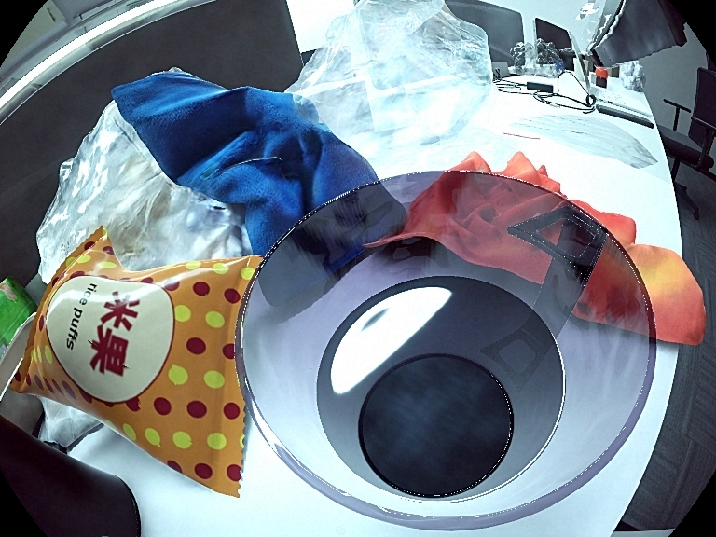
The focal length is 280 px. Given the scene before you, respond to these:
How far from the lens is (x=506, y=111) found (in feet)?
1.447

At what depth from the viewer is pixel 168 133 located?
7.11 inches

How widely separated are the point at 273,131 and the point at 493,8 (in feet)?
4.428

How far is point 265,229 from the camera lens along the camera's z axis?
0.622 ft

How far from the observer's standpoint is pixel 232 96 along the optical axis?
0.628 ft

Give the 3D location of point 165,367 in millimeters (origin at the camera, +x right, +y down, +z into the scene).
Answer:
(-98, 50, 115)

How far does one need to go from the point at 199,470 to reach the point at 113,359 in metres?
0.072

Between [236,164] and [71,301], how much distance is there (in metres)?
0.147

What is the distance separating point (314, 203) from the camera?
0.219m

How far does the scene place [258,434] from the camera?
0.125m

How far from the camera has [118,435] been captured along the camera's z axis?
0.413 feet

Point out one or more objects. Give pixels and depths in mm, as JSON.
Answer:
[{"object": "flat clear bag", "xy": [580, 135], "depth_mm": 315}, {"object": "clear dark cup", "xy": [430, 301], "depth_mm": 92}, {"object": "blue cloth", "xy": [213, 146], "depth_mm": 195}]

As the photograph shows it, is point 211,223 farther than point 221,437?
Yes

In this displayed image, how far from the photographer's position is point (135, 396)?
101 mm

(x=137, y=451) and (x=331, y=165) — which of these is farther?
(x=331, y=165)

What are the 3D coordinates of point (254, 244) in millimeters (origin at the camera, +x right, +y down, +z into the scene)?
(-72, -16, 186)

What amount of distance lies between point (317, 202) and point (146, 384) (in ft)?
0.570

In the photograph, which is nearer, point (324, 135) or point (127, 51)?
point (324, 135)
